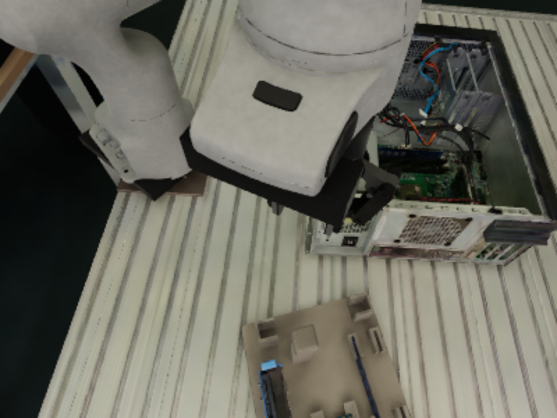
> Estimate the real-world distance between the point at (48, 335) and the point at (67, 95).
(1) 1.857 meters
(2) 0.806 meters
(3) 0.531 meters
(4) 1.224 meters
2
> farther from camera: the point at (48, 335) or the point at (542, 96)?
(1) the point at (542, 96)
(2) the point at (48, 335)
2
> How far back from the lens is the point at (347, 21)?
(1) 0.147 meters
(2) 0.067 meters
1
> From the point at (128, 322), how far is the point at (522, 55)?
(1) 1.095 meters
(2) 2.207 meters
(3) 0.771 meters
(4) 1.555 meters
1
